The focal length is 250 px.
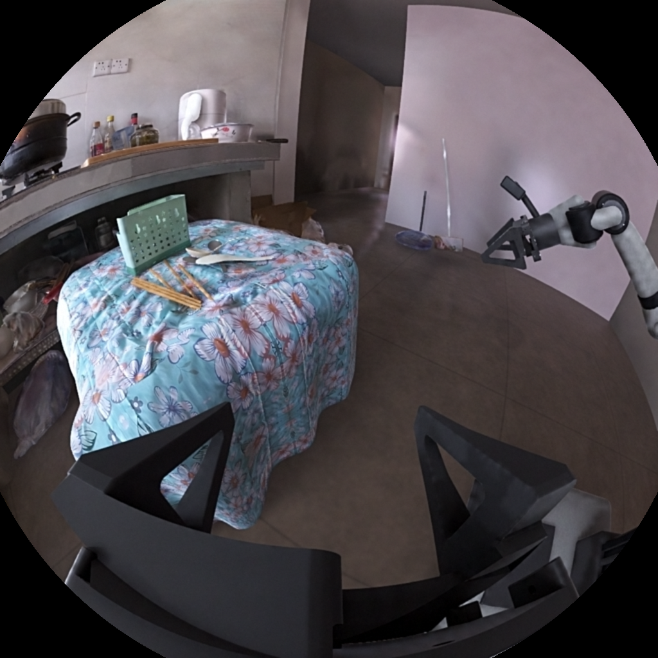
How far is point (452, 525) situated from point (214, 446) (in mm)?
105

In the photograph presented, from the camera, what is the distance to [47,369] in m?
0.466

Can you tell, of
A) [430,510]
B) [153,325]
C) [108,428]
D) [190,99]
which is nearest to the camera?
[430,510]

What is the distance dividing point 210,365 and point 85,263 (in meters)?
0.942

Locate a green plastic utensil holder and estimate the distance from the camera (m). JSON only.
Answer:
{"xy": [173, 225], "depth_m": 0.510}

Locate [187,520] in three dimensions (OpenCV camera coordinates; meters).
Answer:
(-0.056, 0.076, 0.069)

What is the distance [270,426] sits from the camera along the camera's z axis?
1.591 feet

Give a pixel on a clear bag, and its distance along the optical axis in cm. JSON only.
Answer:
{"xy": [42, 324], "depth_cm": 42.2}

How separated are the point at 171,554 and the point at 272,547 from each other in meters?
0.020

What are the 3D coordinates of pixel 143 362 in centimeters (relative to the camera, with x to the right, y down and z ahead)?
(-24.2, 4.4, 26.7)

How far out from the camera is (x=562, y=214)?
0.239 metres

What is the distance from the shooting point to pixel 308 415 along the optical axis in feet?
1.912

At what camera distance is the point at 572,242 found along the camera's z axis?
0.247 m

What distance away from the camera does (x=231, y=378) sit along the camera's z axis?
0.336 m

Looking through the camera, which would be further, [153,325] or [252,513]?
[252,513]

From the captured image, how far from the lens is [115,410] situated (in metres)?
0.216

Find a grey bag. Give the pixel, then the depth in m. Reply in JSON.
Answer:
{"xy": [47, 378], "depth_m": 0.467}

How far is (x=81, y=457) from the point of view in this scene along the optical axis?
3.7 centimetres

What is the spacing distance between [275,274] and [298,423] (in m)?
0.338

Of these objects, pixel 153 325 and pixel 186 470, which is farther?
pixel 153 325
